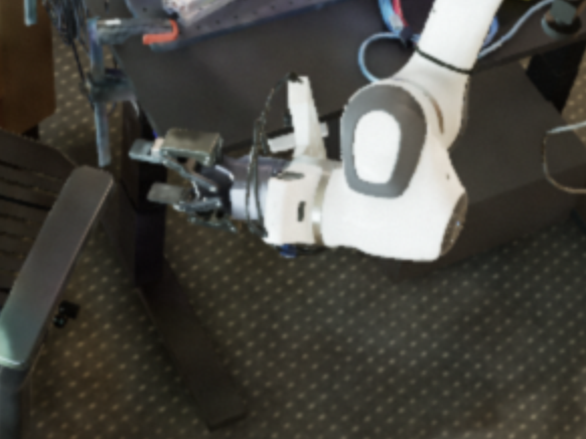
**Question:** What depth would a depth sensor at the camera report for the point at (3, 139)?
a. 0.9 meters b. 1.8 meters
**Answer:** b

**Question:** How far would I have to move to get from the point at (174, 337) to the point at (3, 139) in a straight line?
a. 0.5 meters b. 0.3 meters
**Answer:** a

**Question:** What's the z-distance of the point at (174, 337) from the camera?
a. 4.8 meters b. 10.5 meters c. 2.2 meters
**Answer:** c

**Question:** Find the depth of the point at (472, 389).
a. 1.2 meters b. 2.2 meters
**Answer:** b

